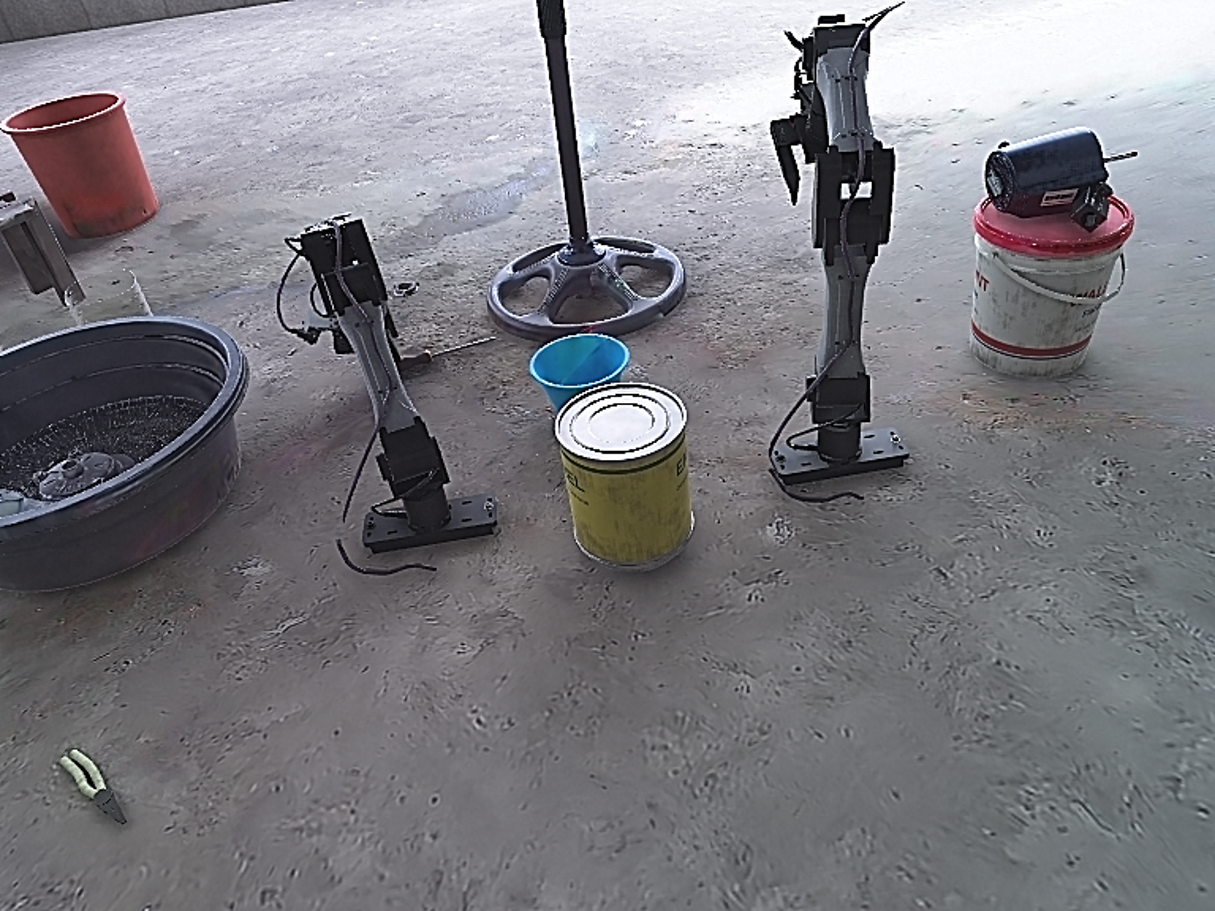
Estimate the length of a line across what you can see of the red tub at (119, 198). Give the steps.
Physical size ~ 40.3 cm
Opposite edges: (58, 99), (101, 236)
Size in the image = sqrt((101 - 58)**2 + (236 - 99)**2) = 144 px
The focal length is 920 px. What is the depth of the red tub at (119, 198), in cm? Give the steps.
Depth = focal length * physical size / size in the image = 920 * 40.3 / 144 = 257.5 cm
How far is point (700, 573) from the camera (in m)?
1.256
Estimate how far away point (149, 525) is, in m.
1.367
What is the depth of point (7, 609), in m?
1.356
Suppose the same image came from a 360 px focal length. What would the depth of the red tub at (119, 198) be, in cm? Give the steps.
Depth = focal length * physical size / size in the image = 360 * 40.3 / 144 = 100.7 cm
